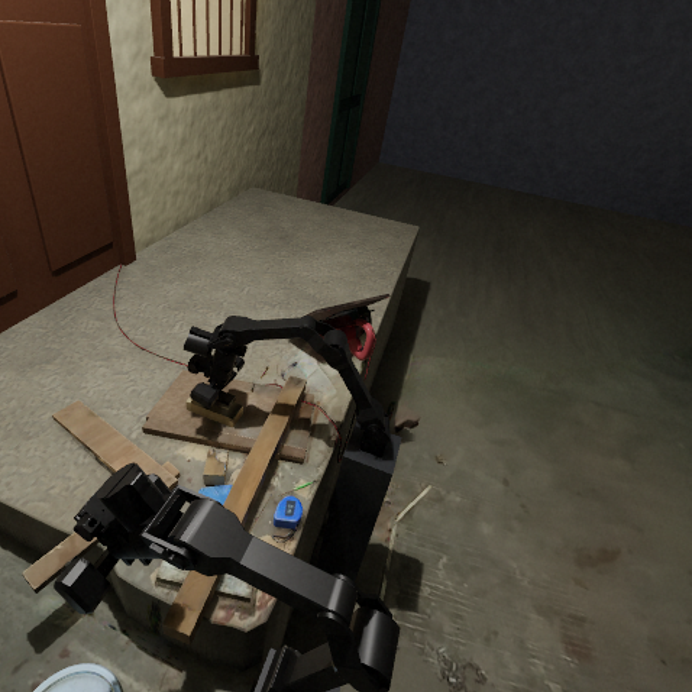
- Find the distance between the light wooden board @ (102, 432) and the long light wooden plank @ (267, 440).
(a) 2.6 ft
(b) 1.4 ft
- b
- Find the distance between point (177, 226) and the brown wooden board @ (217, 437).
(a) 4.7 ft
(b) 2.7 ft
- a
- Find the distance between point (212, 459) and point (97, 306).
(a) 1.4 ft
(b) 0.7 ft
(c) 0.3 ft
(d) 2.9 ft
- d
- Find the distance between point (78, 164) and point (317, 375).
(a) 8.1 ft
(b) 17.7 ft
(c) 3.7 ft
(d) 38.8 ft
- c
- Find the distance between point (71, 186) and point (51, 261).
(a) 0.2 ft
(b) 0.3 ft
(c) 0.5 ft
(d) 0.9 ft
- d
